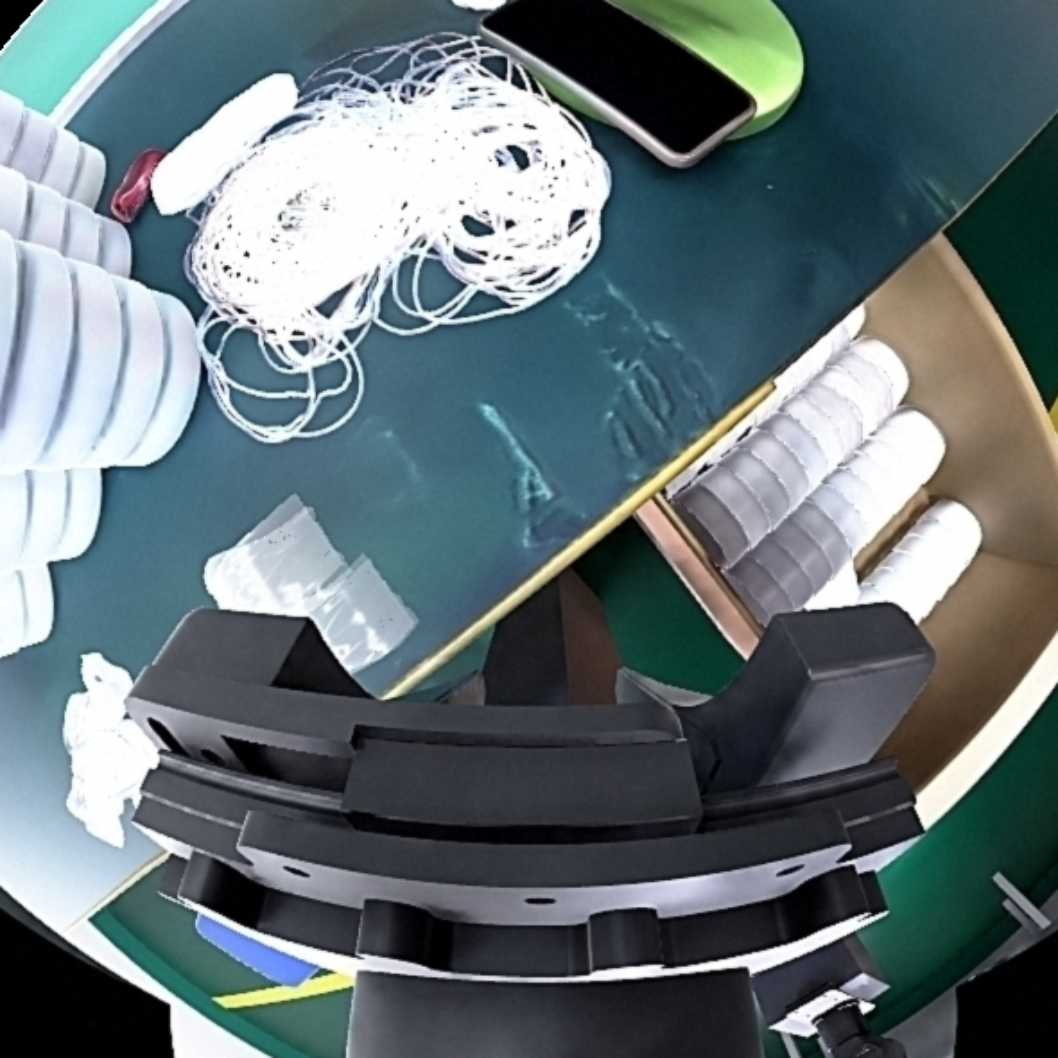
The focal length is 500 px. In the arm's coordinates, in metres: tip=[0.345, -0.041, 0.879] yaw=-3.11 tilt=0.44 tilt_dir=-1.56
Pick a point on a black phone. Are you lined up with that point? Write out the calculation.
Black phone: at (610, 74)
Spot straight below the gripper: (547, 490)
Error right in the picture: about 0.035 m
Error up in the picture: about 0.293 m
Picture right, in the arm's axes = (cos(yaw), sin(yaw)) = (cos(-3.11), sin(-3.11)) = (-1.000, -0.032)
Picture up, in the arm's axes = (-sin(yaw), cos(yaw)) = (0.032, -1.000)
Move = error right * picture right + error up * picture up = 0.035 * (-1.000, -0.032) + 0.293 * (0.032, -1.000) = (-0.026, -0.294) m
Target = tip + move = (0.345, -0.041) + (-0.026, -0.294) = (0.319, -0.335) m
Length of the move = sqrt((-0.026)^2 + (-0.294)^2) = 0.295 m
Lined up (within 0.02 m)? 0.295 >= 0.02, so no
